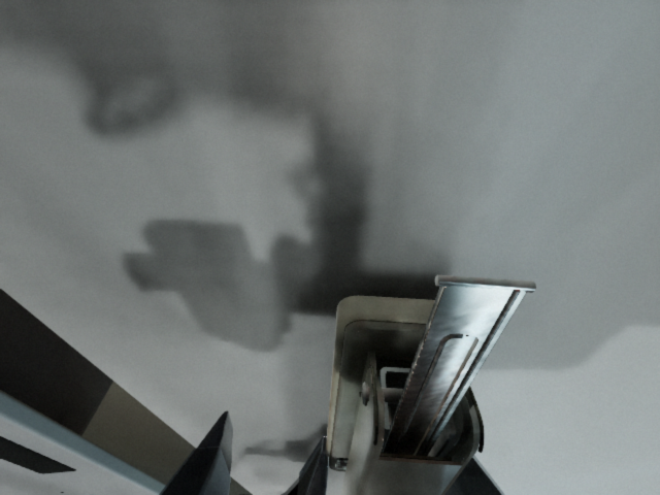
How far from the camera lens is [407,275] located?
0.091 meters

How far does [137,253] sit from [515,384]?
0.491 ft

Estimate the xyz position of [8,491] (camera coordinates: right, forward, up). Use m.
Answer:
(-0.485, 0.470, -0.368)

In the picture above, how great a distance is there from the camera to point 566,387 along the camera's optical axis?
127 mm

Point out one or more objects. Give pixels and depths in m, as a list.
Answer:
- beige stapler (373, 432): 0.063 m

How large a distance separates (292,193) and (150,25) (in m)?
0.040

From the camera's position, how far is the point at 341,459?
0.527 feet

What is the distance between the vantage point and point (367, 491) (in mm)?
78

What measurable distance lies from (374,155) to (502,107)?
25mm

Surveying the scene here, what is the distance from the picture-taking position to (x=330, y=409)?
12.2 centimetres

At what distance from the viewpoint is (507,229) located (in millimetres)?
77

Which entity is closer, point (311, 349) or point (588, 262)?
point (588, 262)

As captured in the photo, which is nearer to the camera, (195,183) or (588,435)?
(195,183)

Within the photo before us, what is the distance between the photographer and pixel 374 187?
7.2cm

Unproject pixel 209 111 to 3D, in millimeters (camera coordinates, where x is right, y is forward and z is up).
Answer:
(-25, 64, 28)

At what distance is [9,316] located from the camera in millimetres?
394

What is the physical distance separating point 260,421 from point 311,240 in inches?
5.82

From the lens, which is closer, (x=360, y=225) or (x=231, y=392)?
(x=360, y=225)
